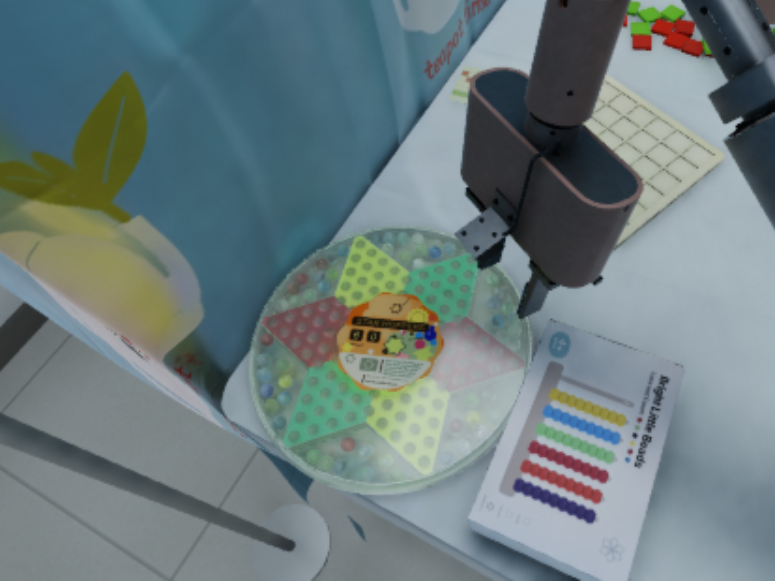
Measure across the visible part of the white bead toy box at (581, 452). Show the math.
Physical size ≈ 19.2 cm
Edge pixels: (543, 562), (620, 343)
Size in pixels = √((620 − 543)² + (562 − 343)²) = 232 px
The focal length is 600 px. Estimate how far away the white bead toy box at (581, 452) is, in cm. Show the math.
Distance = focal length × physical size ÷ size in pixels = 600 × 19.2 ÷ 232 = 49.7 cm
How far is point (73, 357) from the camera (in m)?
1.462
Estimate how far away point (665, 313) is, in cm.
61.1
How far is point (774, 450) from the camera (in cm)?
53.7
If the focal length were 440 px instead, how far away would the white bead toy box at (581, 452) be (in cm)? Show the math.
Distance = focal length × physical size ÷ size in pixels = 440 × 19.2 ÷ 232 = 36.4 cm
